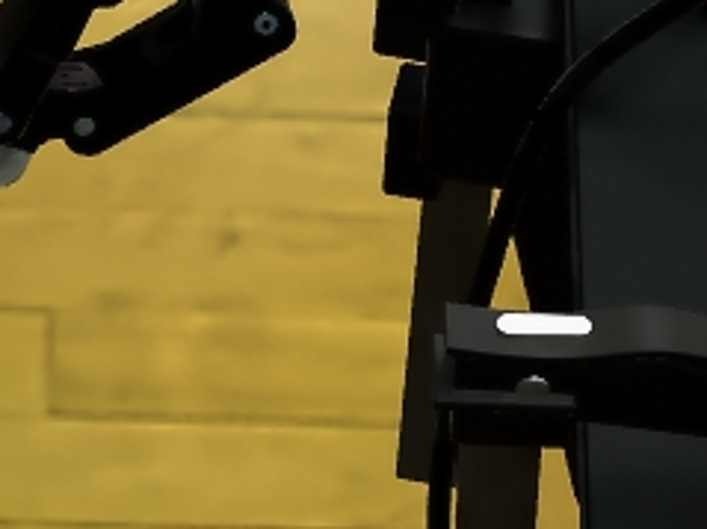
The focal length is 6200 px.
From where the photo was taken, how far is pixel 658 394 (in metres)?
1.20

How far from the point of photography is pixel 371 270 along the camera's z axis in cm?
248.6

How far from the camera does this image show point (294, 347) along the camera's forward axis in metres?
2.45

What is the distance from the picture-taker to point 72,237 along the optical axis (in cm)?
249.1

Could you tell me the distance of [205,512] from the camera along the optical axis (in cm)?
238.5

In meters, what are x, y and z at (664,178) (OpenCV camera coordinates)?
(0.065, -0.018, 1.298)

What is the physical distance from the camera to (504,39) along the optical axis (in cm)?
138.9

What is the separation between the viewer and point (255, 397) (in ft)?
7.98

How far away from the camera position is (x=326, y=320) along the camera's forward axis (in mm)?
2464

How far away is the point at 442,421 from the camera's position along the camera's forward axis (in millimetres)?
1364
